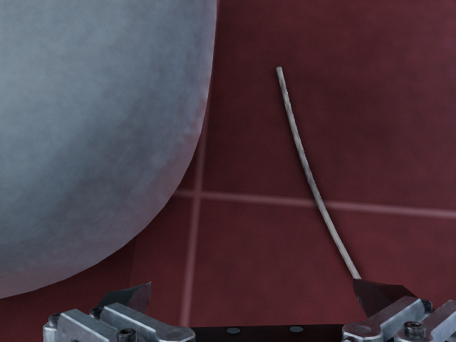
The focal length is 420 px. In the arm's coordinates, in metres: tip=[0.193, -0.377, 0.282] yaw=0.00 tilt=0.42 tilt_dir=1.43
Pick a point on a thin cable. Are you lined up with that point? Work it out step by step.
Thin cable: pixel (345, 258)
Where the gripper would land: (230, 302)
Offset right in the picture ~ 0.119 m
Offset up in the picture ~ 0.040 m
Picture right, in the arm's axes = (cos(yaw), sin(yaw)) = (cos(0.00), sin(0.00)) = (1.000, 0.000)
Picture up, in the arm's axes = (-sin(yaw), cos(yaw)) = (0.000, 1.000)
Move = offset right * picture right + offset up * picture up = 0.119 * (1.000, 0.000) + 0.040 * (0.000, 1.000) = (0.119, 0.040) m
Goal = tip + move = (0.193, -0.377) + (0.119, 0.040) = (0.312, -0.337) m
Distance to move = sqrt(0.119**2 + 0.040**2) = 0.126 m
Lined up (within 0.02 m)? 0.126 >= 0.02, so no
